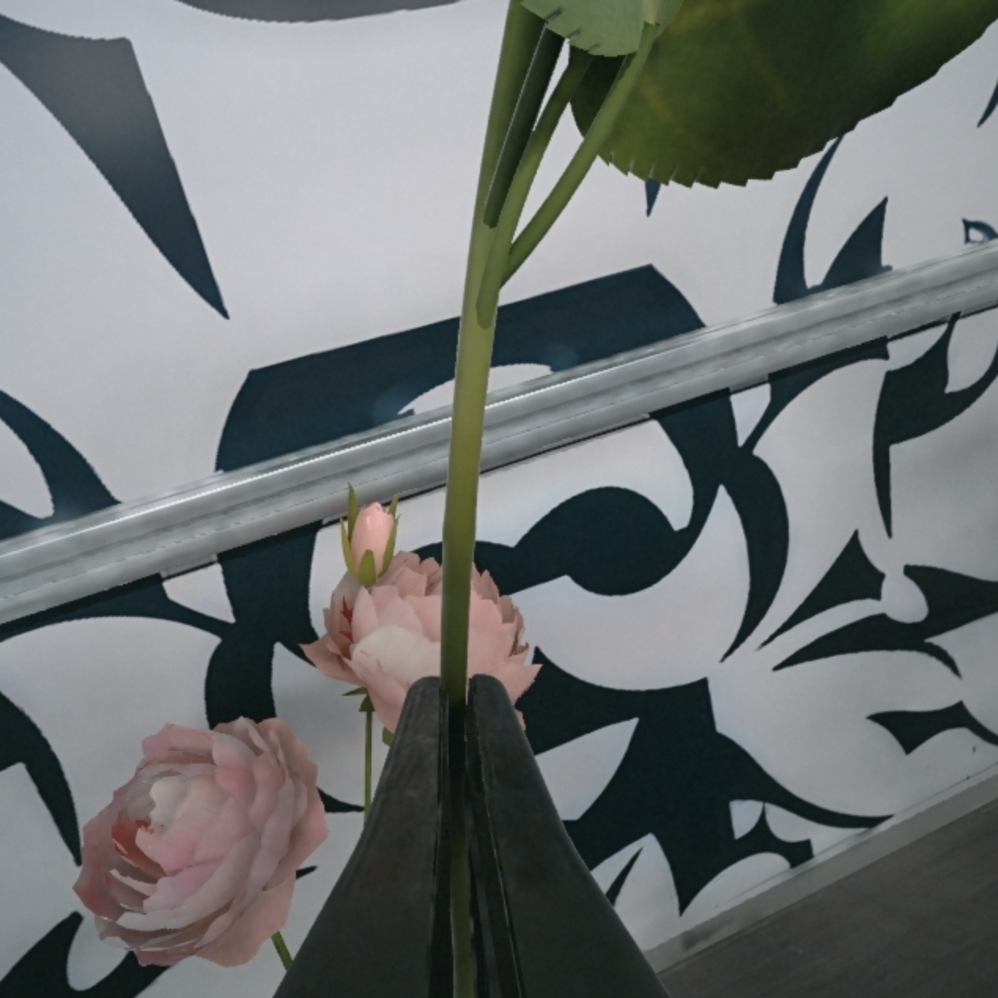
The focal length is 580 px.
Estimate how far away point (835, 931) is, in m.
0.394
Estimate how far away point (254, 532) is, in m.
0.268
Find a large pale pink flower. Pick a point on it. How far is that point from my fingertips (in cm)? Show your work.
Where the fingertips would meet: at (455, 705), depth ~ 9.8 cm
Large pale pink flower: at (200, 798), depth ~ 17.0 cm
Ahead = object depth - fingertip depth = 17.0 - 9.8 = 7.2 cm
Right of the fingertips ~ -7.4 cm
Down from the fingertips ~ 6.0 cm
Total distance = sqrt(ahead**2 + right**2 + down**2) = sqrt(7.2**2 + (-7.4)**2 + 6.0**2) = 11.9 cm
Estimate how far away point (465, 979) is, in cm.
11.7
